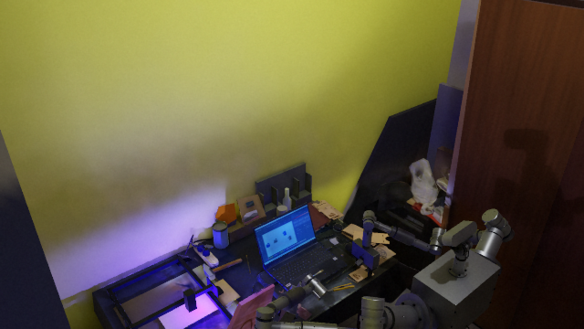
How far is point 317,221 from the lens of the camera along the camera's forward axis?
2675 mm

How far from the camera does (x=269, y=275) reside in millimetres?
2311

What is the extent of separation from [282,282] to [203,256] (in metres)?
0.459

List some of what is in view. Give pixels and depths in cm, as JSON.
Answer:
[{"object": "picture board", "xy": [250, 215], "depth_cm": 258.1}, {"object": "desk organiser", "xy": [301, 191], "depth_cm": 287.1}, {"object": "rectangular framed panel", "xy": [131, 312], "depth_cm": 212.1}, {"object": "black laptop tray", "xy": [349, 260], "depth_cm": 240.4}]

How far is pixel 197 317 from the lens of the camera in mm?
2085

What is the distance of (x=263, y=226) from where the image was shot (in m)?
2.318

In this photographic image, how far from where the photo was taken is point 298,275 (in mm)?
2289

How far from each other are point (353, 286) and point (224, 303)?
0.630m

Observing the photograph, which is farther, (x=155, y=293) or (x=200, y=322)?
(x=155, y=293)

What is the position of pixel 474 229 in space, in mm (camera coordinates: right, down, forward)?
(655, 235, 1645)

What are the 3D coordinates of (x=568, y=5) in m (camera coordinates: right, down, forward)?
(1.218, -0.702, 2.018)

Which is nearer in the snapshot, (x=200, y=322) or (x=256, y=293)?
(x=256, y=293)

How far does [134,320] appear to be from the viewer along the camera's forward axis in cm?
208.0

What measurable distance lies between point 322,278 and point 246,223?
1.820 ft

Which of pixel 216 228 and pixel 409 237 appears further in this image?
pixel 216 228

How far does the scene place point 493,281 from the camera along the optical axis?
1.723 metres

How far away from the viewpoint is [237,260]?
2.404 meters

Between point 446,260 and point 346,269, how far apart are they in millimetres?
702
